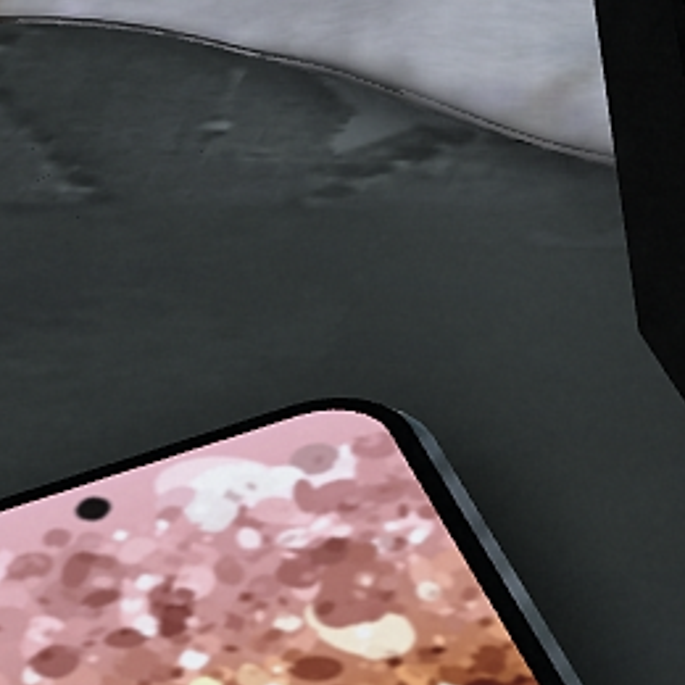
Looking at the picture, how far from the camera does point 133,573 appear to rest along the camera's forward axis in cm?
59.4

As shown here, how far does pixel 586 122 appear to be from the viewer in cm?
65.7

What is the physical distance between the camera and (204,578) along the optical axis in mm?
592

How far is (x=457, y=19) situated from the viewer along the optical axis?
0.675 metres

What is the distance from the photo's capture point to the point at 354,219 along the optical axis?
656 millimetres

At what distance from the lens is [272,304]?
2.121 ft

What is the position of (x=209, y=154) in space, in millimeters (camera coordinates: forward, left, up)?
(671, 14, 20)

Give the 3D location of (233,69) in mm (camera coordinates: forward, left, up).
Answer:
(684, 12, 29)

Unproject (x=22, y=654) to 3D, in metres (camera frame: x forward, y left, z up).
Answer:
(0.587, 0.030, -0.029)

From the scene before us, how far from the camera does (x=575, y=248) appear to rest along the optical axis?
0.646 metres

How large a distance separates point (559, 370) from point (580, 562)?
0.032 m

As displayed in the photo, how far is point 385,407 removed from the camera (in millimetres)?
610

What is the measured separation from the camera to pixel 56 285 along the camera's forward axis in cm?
65.6
